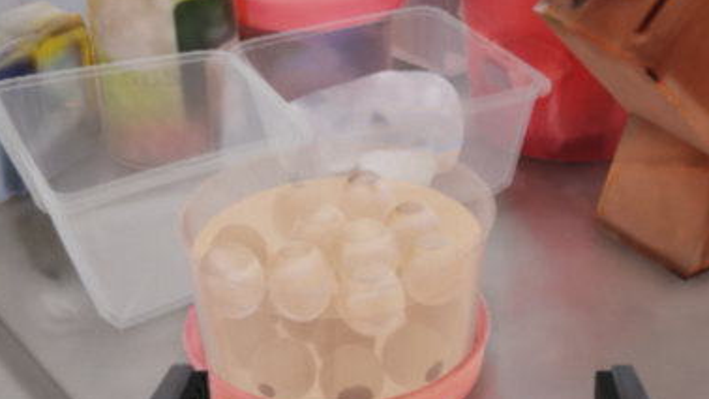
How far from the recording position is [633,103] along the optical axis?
1.749 feet

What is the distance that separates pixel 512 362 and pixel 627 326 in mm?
62

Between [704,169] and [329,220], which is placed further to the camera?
[704,169]

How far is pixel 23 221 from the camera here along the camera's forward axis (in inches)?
23.76

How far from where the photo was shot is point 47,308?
0.529 meters

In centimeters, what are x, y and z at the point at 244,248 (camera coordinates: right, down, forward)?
(-4.4, 2.0, 44.5)

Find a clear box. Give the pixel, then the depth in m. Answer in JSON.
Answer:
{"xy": [149, 139], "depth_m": 0.612}

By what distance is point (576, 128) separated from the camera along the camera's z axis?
631 mm

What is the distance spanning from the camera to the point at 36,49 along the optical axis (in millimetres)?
628

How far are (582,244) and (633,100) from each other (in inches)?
3.28

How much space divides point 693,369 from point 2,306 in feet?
1.062

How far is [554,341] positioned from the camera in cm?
48.8

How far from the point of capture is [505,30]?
0.615 m

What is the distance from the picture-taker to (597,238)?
1.859 ft

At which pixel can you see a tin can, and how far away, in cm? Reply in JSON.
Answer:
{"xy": [201, 12], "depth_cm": 61.2}

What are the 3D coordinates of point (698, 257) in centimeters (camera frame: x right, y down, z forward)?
(16.9, 2.8, 52.2)

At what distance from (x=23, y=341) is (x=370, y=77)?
256mm

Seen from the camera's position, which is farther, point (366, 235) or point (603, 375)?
point (366, 235)

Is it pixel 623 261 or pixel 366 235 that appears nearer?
pixel 366 235
